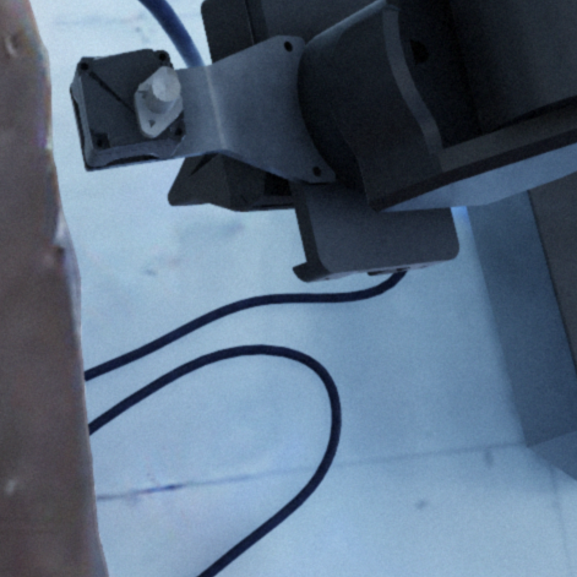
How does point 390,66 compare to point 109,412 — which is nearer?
point 390,66

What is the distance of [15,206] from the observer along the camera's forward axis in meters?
0.576

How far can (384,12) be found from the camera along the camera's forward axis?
313mm

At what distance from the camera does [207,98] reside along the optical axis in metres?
0.324

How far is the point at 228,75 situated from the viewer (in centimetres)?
33.0

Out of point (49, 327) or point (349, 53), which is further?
point (49, 327)

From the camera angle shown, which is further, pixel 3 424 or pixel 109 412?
pixel 109 412

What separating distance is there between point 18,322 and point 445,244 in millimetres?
260

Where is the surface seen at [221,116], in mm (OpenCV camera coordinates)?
(-19, -49, 325)

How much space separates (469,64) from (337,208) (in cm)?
6.7

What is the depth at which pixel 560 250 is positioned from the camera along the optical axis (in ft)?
3.980

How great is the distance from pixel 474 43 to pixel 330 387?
1115 mm

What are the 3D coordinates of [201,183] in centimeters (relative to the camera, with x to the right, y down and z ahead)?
(-3.0, -3.6, 39.4)

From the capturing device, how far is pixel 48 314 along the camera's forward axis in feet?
1.852

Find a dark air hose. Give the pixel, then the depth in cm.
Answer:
[126, 358], 137.9 cm

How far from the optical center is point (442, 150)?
30.9 cm

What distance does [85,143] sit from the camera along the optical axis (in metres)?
0.307

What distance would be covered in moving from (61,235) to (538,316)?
2.590 ft
